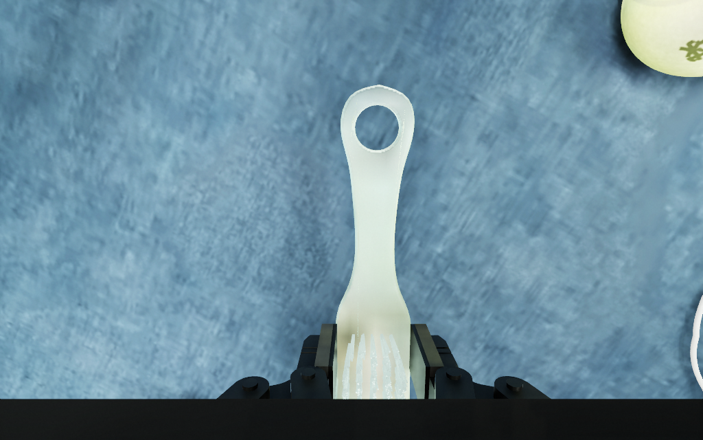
(1) What's the forward offset of the white usb cable from the fingertips along the tool axis?
Solution: 51 mm
(2) I need to line up with the white usb cable. How far sideways?
Solution: 188 mm right
